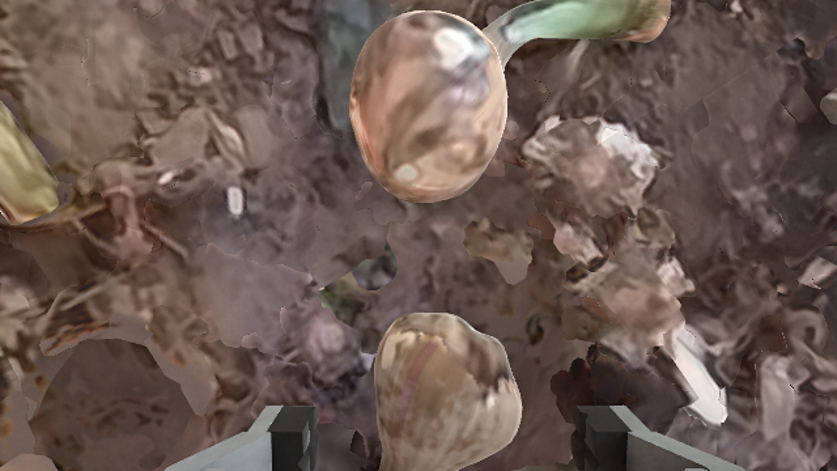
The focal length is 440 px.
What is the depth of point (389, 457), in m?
0.142
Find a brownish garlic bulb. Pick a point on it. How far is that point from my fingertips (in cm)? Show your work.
Where the fingertips would meet: pixel (444, 425), depth ≈ 13.3 cm
Brownish garlic bulb: pixel (447, 414), depth ≈ 12.8 cm
Ahead = object depth − fingertip depth = 12.8 − 13.3 = -0.5 cm
Right of the fingertips ≈ 0.1 cm
Down from the fingertips ≈ -0.6 cm
Distance = √(ahead² + right² + down²) = √((-0.5)² + 0.1² + (-0.6)²) = 0.8 cm
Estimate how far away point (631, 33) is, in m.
0.150
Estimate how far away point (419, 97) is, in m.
0.116
